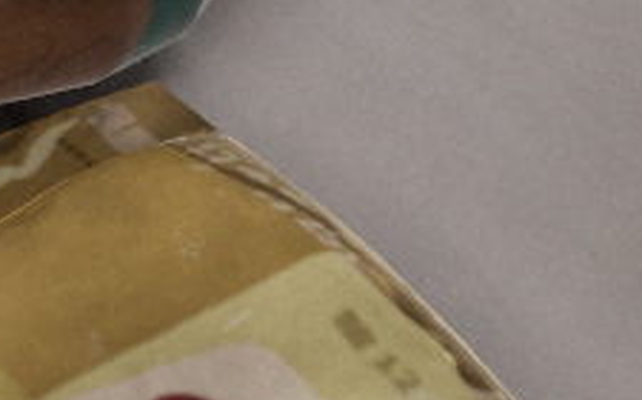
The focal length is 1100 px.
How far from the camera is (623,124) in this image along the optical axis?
0.562ft

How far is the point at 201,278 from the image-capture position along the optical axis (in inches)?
4.43

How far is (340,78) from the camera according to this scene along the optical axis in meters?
0.171

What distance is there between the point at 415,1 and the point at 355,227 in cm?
4.5

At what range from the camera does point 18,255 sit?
4.58 inches

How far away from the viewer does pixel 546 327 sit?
0.151m

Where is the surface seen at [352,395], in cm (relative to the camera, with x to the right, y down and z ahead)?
(0.3, 1.9, 10.6)

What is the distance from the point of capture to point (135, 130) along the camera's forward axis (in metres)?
0.139

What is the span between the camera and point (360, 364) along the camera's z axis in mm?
108

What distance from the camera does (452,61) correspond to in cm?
17.5

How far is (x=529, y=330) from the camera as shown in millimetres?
150

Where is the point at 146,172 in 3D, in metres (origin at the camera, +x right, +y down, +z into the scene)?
(-0.019, -0.003, 0.122)

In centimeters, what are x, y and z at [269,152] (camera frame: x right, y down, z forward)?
(-0.7, -0.7, 16.3)
